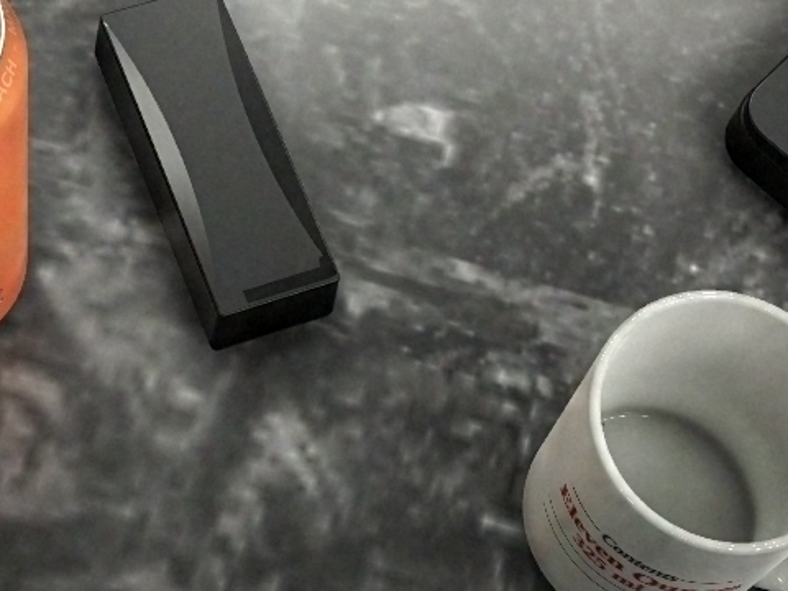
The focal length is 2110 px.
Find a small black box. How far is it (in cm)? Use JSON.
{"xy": [206, 174], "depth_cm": 70.0}
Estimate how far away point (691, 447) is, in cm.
70.3
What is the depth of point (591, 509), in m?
0.623
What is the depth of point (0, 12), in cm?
56.8
